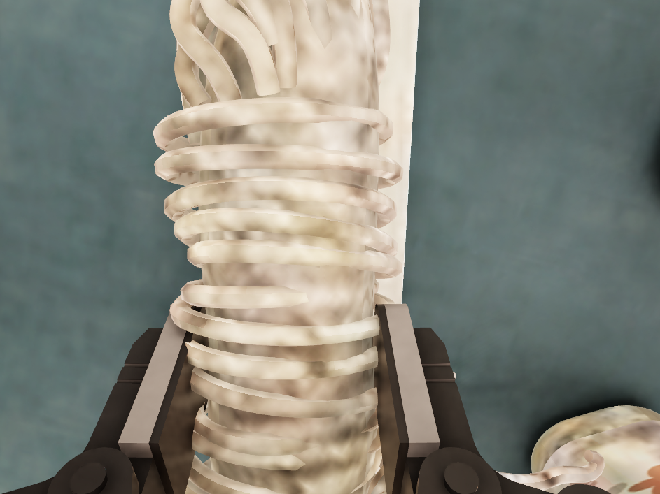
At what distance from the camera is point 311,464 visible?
0.101m

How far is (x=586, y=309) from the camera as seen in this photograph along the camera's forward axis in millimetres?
198

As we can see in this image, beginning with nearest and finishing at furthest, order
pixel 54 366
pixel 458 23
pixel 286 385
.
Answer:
pixel 286 385, pixel 458 23, pixel 54 366

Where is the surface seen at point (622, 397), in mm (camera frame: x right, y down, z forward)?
(123, 64, 208)

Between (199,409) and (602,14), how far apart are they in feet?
0.590

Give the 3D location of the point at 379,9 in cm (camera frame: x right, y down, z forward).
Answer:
(1.0, -4.8, 9.8)

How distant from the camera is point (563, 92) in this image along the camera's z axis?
0.579 ft

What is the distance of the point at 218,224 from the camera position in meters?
0.087

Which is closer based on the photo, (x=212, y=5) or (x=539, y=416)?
(x=212, y=5)

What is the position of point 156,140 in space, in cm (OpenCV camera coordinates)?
(-3.3, -2.0, 9.2)

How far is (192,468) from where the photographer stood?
0.343 ft

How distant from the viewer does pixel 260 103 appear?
0.082m

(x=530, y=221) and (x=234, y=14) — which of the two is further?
(x=530, y=221)

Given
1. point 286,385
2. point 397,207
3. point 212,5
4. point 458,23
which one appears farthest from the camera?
point 458,23

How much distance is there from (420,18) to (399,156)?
61 mm

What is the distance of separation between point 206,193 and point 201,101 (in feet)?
0.060

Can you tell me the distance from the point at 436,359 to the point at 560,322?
0.400 ft

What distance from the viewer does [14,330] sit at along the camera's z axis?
19.5 cm

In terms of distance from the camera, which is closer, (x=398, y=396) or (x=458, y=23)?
(x=398, y=396)

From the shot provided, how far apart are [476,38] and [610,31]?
0.152ft

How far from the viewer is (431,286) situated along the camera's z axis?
7.63 inches

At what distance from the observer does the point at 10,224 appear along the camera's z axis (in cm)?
18.4

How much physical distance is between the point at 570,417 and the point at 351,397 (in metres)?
0.149
